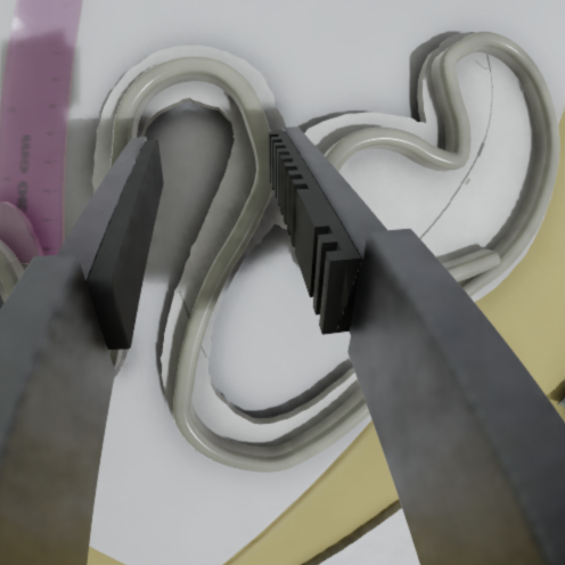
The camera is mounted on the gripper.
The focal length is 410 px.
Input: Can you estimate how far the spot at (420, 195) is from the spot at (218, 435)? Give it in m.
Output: 0.112 metres
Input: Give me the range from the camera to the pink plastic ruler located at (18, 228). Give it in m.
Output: 0.120 metres
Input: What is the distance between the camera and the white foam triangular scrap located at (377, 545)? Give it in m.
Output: 0.175 metres
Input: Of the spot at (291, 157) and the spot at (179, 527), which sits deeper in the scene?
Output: The spot at (179, 527)
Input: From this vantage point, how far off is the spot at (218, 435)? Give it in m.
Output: 0.142 metres
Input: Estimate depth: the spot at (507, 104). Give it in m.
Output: 0.137 metres
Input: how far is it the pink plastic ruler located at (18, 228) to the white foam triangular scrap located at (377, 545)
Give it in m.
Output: 0.211 metres
